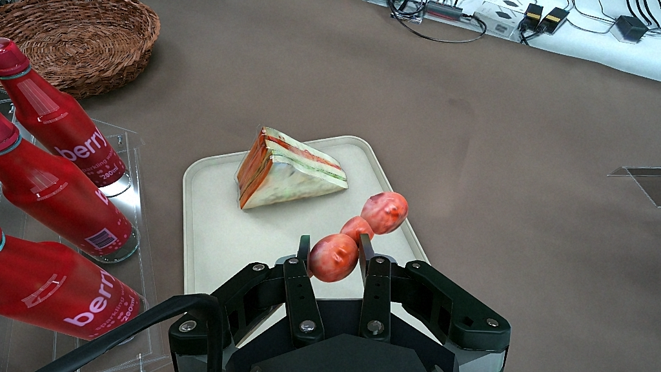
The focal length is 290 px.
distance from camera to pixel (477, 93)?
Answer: 57.7 centimetres
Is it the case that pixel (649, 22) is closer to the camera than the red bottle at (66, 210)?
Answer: No
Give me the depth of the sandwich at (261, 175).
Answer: 31.4 centimetres
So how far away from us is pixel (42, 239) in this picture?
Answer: 33.5 centimetres
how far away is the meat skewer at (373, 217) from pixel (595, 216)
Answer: 40.6 centimetres
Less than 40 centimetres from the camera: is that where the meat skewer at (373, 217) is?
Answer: Yes
